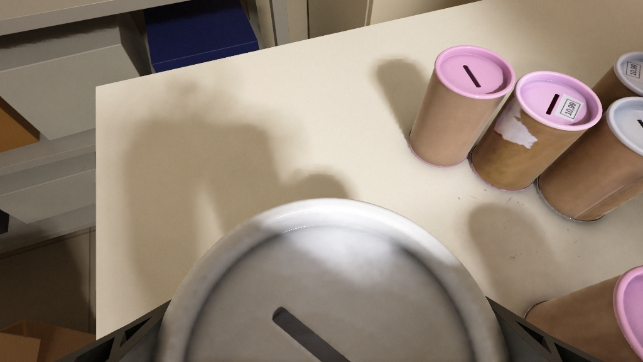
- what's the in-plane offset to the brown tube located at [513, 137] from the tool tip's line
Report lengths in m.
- 0.178 metres to the right, 0.005 metres up
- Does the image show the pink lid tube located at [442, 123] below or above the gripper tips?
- above
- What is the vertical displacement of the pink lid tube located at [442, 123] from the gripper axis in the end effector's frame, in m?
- 0.015 metres up
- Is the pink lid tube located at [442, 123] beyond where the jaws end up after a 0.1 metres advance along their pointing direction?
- yes
